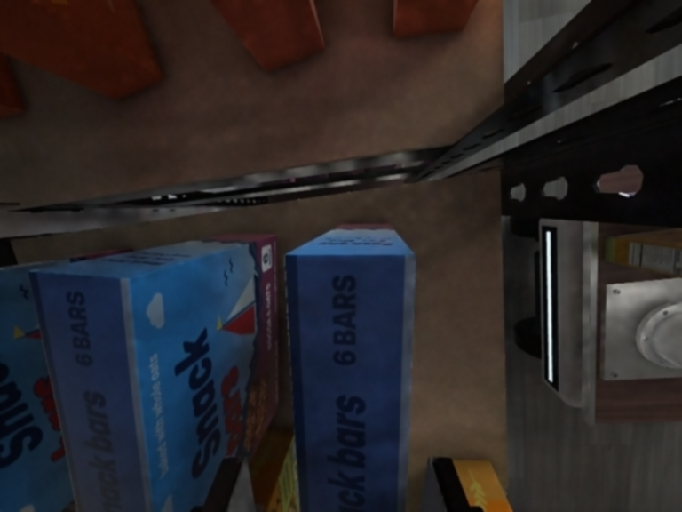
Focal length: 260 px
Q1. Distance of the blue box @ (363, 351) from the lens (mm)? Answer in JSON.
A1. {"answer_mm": 77}

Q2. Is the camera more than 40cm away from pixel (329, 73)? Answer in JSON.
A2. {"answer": false}

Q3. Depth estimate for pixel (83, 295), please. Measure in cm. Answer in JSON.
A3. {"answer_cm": 8.8}

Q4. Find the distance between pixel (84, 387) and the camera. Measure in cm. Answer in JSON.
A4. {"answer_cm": 9.5}

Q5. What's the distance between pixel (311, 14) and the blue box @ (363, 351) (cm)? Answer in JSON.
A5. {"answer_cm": 18.4}

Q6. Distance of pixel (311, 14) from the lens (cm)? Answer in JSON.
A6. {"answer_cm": 14.9}

